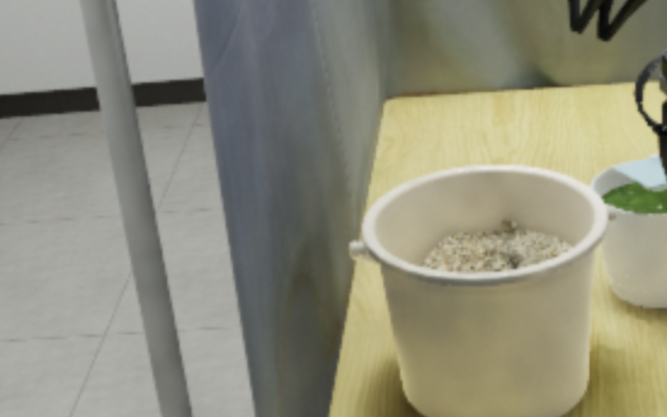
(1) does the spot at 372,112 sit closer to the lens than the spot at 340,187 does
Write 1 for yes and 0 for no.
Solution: 0
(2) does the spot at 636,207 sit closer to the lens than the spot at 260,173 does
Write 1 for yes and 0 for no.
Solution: 0
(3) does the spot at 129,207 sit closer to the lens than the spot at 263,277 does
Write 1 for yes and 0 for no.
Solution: 1
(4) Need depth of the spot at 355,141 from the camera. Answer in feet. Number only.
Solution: 5.2
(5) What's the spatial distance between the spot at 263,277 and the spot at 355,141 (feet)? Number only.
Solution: 1.8
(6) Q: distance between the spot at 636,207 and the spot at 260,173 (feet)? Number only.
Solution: 1.5
